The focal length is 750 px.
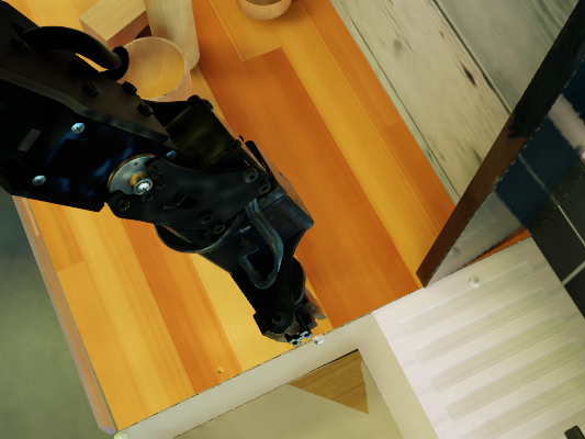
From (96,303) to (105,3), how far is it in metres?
0.204

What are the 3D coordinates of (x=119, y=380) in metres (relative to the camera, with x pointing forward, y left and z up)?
(0.441, 0.101, -0.094)

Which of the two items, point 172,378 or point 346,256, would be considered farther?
point 346,256

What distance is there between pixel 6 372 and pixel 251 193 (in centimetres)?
79.7

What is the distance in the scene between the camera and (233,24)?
1.780ft

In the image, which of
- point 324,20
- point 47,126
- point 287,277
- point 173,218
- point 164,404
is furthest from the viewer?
point 324,20

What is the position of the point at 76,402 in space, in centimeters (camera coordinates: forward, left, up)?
(96.4, 27.6, -23.3)

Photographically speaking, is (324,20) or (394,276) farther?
(324,20)

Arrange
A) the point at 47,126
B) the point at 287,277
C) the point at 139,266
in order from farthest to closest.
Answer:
the point at 139,266, the point at 287,277, the point at 47,126

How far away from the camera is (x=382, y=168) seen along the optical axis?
1.638ft

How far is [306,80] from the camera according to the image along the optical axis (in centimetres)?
52.5

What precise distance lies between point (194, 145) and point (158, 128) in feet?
0.112

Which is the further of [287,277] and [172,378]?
[172,378]

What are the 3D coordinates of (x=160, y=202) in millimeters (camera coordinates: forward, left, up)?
(266, 47, 6)

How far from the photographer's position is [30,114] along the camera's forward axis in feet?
0.716

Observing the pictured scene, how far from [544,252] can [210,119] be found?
27.4 centimetres

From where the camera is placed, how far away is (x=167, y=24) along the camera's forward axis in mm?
475

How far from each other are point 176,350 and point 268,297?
13.1cm

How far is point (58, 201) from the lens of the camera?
242 mm

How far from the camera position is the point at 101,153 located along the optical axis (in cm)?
23.9

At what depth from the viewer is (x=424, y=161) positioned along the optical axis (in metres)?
0.502

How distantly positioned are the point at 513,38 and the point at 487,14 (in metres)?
0.021

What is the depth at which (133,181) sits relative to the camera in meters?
0.250
